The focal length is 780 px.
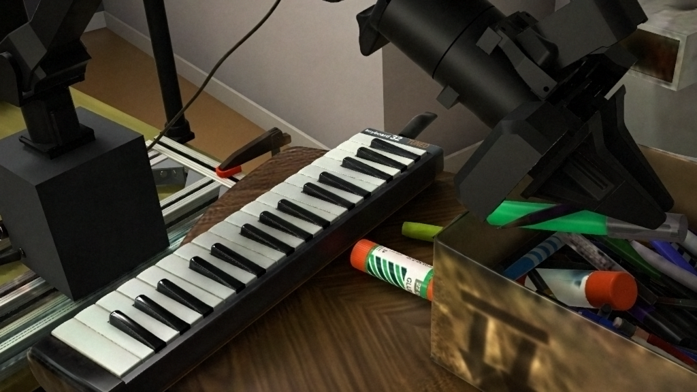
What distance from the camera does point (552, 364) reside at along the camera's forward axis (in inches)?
18.56

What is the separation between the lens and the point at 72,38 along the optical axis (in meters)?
0.794

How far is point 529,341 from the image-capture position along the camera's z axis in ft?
1.565

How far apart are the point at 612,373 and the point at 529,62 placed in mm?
181

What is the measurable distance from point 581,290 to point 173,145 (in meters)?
0.832

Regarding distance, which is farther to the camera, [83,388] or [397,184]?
[397,184]

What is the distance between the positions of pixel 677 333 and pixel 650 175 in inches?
4.62

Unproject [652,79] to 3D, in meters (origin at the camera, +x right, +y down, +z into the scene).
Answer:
(0.802, -0.306, 2.051)

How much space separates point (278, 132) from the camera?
1.164m

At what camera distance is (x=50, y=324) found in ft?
2.931

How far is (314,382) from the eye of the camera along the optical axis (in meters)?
0.554

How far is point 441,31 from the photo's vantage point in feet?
1.484

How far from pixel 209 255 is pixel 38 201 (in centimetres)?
31.6

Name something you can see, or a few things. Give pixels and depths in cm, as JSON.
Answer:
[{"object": "blue striped marker", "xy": [533, 258], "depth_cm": 57.0}, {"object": "glue stick", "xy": [378, 265], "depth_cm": 63.3}]

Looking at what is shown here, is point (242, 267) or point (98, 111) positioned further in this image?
point (98, 111)

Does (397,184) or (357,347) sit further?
(397,184)

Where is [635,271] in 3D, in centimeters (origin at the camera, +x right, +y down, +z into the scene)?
(22.2, 5.8, 60.2)

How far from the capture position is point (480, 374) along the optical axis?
1.734 ft
